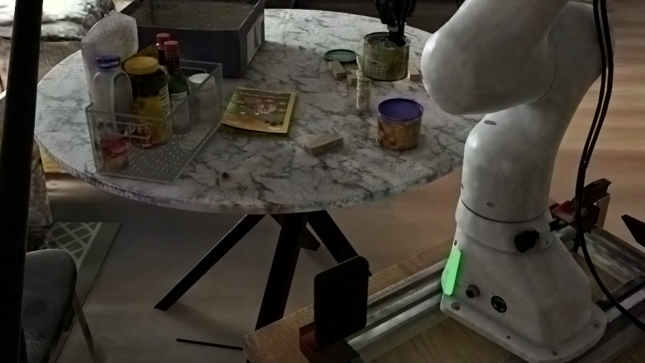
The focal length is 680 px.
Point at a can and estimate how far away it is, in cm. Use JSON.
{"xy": [408, 137], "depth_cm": 128.8}
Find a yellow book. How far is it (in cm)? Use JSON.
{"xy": [269, 106], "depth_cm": 143.4}
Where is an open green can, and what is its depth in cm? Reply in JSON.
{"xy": [385, 57], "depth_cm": 119.4}
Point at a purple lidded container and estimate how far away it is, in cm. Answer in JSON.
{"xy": [391, 108], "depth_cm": 131.0}
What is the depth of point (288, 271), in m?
1.659
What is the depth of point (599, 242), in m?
1.052
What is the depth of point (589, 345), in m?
0.833
